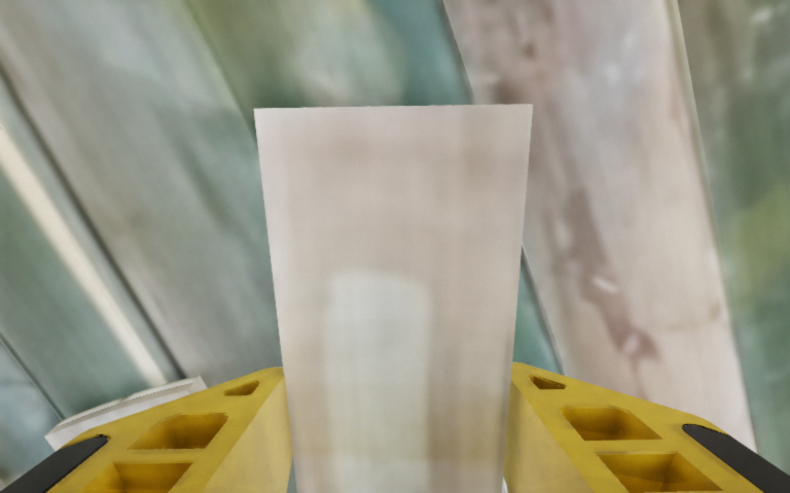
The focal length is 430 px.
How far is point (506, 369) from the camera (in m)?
0.076
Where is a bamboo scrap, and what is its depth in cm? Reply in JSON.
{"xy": [439, 260], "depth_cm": 7.3}
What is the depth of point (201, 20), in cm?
9.8
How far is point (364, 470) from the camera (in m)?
0.092
